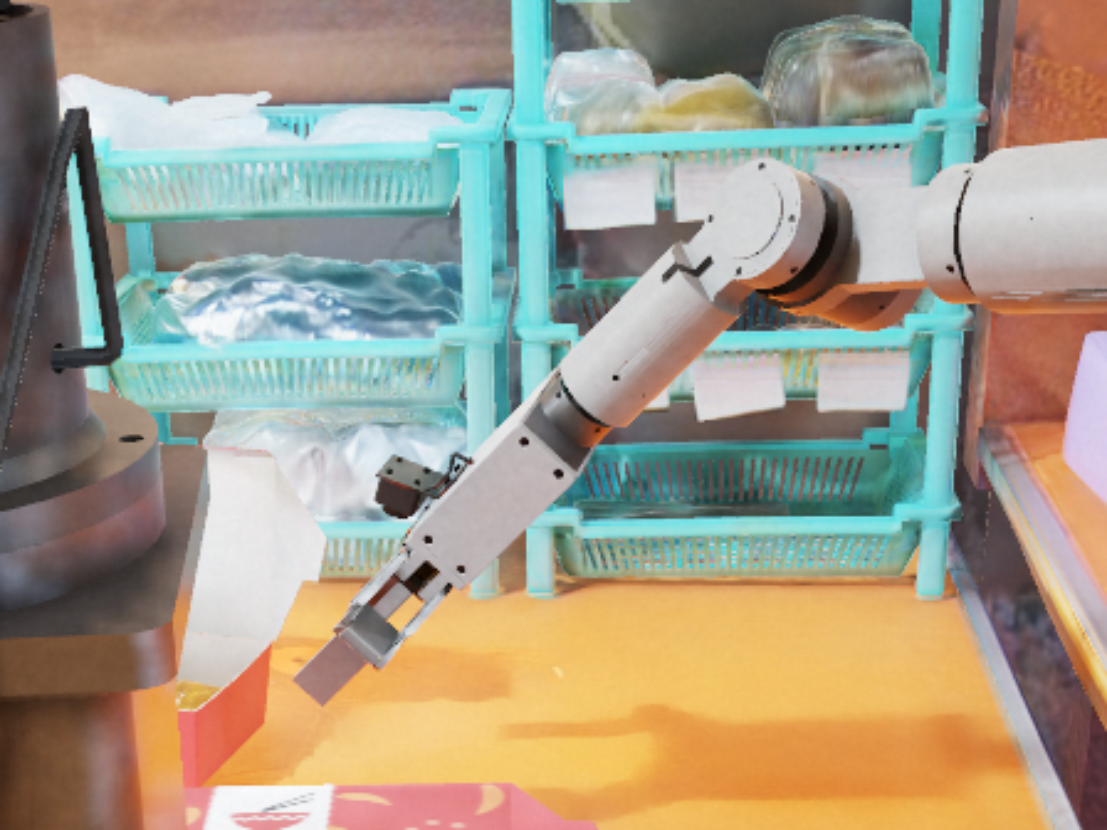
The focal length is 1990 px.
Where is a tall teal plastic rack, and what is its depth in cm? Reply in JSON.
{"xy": [544, 329], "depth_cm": 136.3}
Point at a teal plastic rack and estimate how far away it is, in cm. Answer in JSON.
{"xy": [488, 319], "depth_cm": 136.7}
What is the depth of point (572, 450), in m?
0.995
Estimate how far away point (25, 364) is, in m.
0.467
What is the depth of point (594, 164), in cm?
132.8
